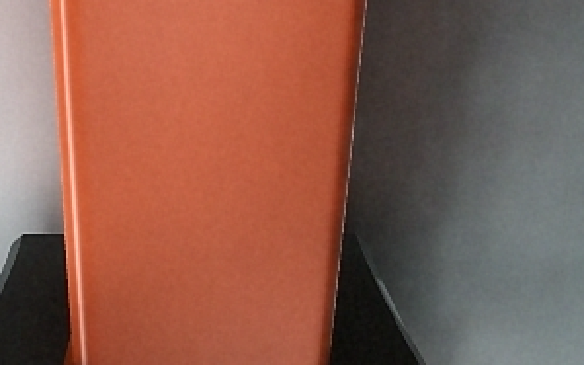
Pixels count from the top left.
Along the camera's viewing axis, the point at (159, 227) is 9 cm out.
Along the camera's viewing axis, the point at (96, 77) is 9 cm out.
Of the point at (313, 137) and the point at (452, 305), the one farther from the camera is the point at (452, 305).
